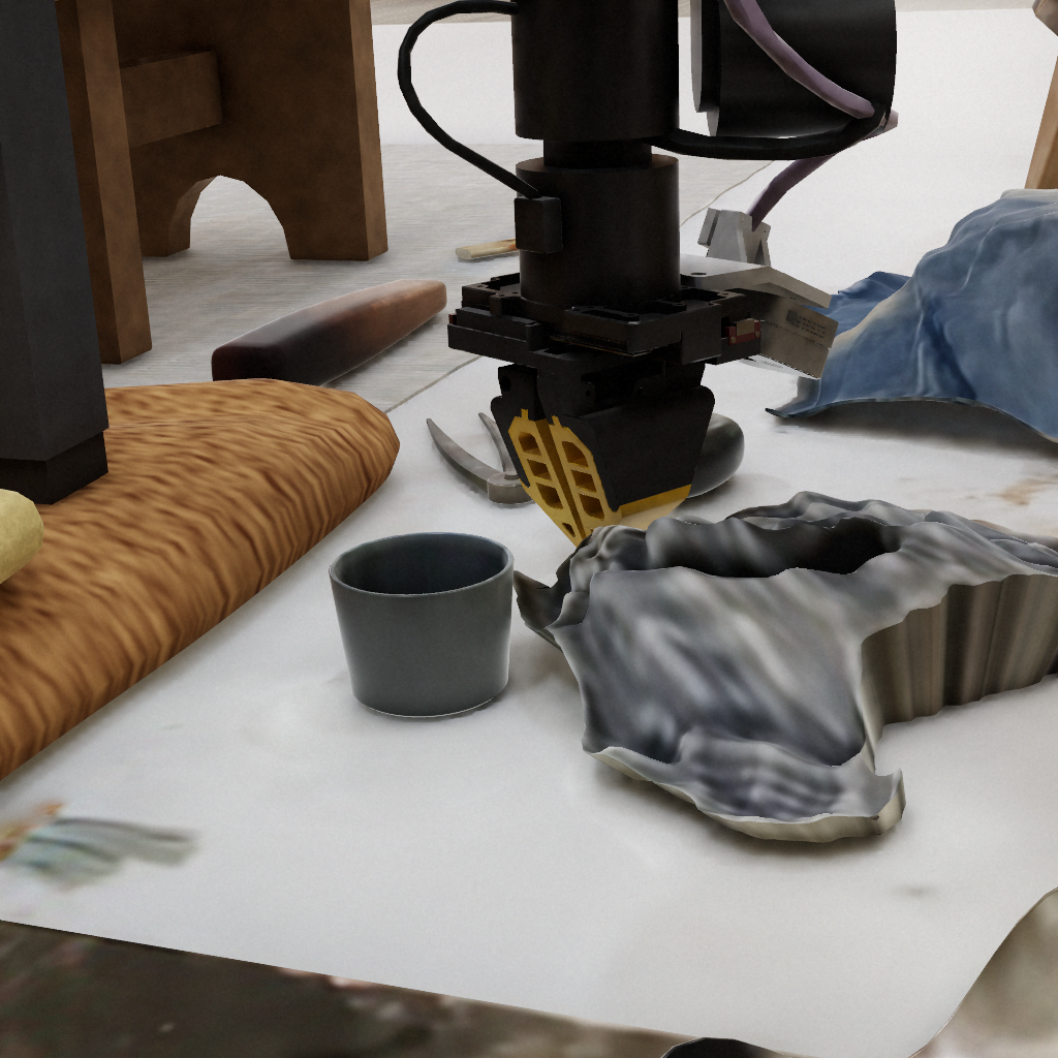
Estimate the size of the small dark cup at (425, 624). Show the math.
Actual size ≈ 5.5 cm
Opposite edges: (338, 624), (511, 624)
Size in the image = 511 − 338 = 173 px
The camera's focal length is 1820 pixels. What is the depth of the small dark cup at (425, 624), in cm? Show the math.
Distance from the camera = focal length × actual size ÷ size in the image = 1820 × 5.5 ÷ 173 = 57.9 cm
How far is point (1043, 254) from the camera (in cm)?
84.2
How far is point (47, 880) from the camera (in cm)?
49.3
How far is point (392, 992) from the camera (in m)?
0.433
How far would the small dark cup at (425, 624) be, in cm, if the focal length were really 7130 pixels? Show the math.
Distance from the camera = focal length × actual size ÷ size in the image = 7130 × 5.5 ÷ 173 = 226.7 cm
